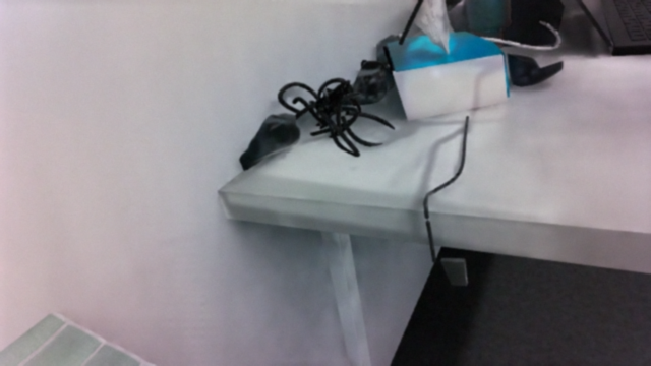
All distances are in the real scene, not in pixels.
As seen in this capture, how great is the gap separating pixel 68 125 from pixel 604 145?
42.2 centimetres

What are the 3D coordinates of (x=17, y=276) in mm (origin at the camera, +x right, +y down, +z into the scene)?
(-196, 59, 247)

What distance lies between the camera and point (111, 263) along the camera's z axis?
0.300 meters

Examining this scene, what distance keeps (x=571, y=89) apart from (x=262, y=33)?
35.5 cm

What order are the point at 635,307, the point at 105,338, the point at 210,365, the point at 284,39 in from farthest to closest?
the point at 635,307
the point at 284,39
the point at 210,365
the point at 105,338

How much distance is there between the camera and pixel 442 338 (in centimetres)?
102.9

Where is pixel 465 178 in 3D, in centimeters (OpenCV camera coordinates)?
(11.9, -0.4, 33.0)

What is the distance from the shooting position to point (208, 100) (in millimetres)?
359

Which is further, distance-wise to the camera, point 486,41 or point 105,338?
point 486,41

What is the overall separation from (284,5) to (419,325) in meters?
0.923

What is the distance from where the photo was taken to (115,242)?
30.0cm

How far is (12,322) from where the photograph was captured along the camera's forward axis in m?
0.248

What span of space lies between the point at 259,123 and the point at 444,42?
22.5 centimetres

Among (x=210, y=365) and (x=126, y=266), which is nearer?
(x=126, y=266)

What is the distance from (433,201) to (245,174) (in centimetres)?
19.4

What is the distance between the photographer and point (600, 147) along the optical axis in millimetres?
336

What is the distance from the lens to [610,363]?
2.965ft

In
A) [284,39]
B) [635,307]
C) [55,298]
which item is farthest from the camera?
[635,307]

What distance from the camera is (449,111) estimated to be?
445 mm

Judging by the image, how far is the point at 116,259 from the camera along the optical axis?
0.994 ft

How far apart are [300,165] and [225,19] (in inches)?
6.11

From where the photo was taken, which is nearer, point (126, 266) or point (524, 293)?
point (126, 266)

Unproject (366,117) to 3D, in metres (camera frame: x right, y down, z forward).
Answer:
(0.048, -0.077, 0.456)
